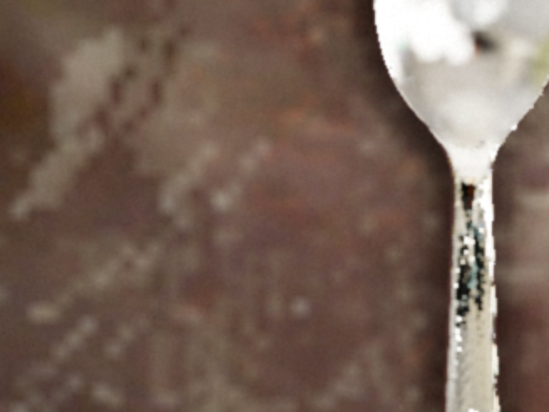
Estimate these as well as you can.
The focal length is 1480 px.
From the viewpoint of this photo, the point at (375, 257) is 231 millimeters away.
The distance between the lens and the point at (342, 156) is 230 millimeters.
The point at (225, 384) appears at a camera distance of 232 millimeters.
